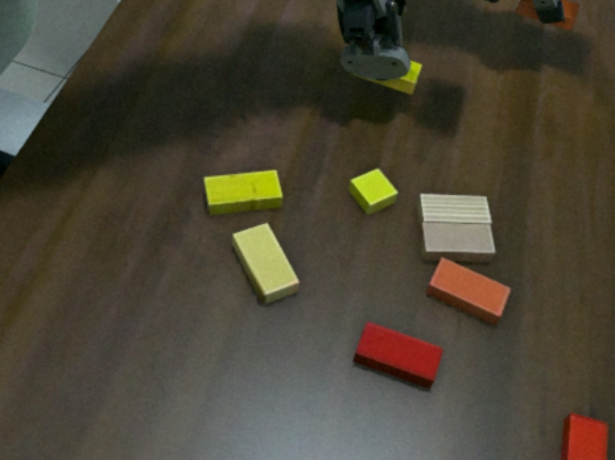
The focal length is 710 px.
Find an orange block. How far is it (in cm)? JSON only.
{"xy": [486, 301], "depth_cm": 55.4}
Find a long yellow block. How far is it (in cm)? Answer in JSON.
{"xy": [251, 197], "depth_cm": 57.0}
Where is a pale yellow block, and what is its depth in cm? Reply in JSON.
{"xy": [258, 252], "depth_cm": 54.2}
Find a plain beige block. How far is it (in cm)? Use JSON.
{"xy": [466, 243], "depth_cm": 58.3}
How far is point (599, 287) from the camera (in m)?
0.60
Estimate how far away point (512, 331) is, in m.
0.56
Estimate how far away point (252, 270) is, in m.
0.53
